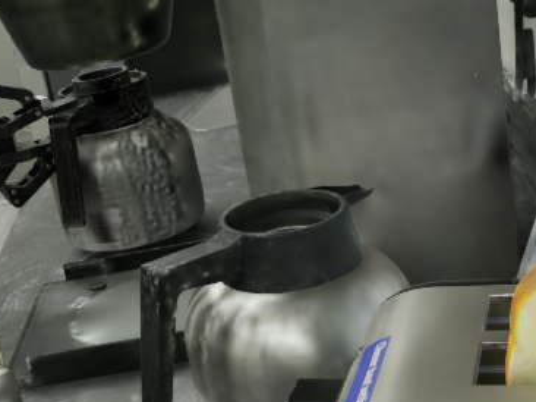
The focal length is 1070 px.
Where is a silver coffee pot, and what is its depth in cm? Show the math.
Position in the image: (123, 182)
Edges: (104, 91), (140, 246)
Size in pixels = √((140 − 104)² + (246 − 91)²) = 159 px
True size ≈ 16.7 cm
Depth = focal length × true size / size in pixels = 1070 × 16.7 / 159 = 112.4 cm
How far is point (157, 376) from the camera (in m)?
0.68
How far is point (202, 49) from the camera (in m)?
1.86
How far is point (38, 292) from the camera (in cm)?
107.5
